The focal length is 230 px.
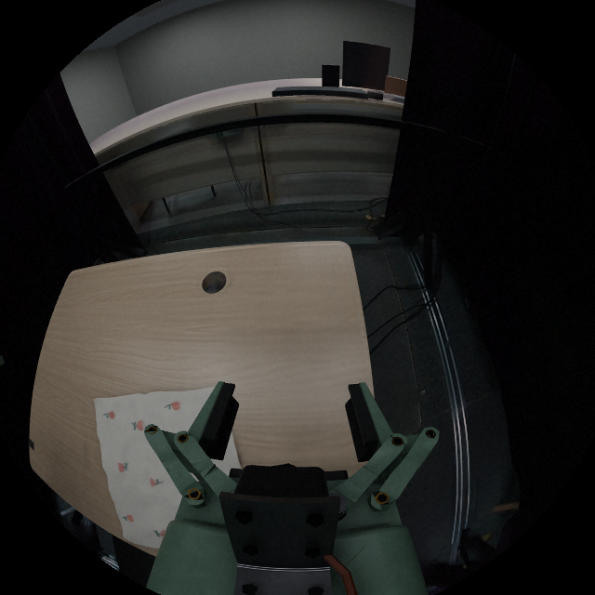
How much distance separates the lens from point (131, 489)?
0.627 ft

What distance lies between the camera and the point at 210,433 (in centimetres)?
9.8

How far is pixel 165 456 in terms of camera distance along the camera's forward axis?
74 millimetres

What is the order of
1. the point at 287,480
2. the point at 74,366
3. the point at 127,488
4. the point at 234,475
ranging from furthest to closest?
the point at 74,366, the point at 127,488, the point at 234,475, the point at 287,480

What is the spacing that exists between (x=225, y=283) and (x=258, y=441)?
10.26 inches

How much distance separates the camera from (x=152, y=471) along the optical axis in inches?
8.47

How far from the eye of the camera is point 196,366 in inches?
12.10

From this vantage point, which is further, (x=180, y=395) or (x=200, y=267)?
(x=200, y=267)

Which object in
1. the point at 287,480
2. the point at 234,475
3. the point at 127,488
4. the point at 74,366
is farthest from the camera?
the point at 74,366

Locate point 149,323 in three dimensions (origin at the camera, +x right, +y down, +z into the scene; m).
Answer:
(-0.268, 0.048, 0.346)

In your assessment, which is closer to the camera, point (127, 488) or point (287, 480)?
point (287, 480)

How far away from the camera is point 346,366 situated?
0.30m

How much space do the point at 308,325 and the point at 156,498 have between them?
0.37m

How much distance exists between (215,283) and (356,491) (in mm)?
373

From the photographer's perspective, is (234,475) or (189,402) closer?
(234,475)

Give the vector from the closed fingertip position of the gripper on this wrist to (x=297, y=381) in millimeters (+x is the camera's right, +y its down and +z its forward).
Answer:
(3, 51, 136)

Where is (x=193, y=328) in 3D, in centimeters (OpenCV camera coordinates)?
(-16.9, 5.1, 34.0)

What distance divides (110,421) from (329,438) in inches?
14.23

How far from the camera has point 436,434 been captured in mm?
85

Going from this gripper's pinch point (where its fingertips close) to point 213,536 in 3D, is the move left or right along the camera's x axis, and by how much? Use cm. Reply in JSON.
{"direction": "left", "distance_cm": 2.4}

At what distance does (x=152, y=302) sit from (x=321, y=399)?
34.5cm

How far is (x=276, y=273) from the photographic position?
387 mm

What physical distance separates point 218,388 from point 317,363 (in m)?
0.19

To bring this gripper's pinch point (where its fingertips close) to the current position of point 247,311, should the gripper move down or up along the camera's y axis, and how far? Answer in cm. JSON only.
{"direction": "up", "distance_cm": 4.1}

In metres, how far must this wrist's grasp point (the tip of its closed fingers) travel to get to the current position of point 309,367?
0.15

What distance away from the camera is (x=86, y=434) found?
0.755 feet

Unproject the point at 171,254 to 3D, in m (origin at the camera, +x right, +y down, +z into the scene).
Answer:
(-0.271, -0.093, 0.428)
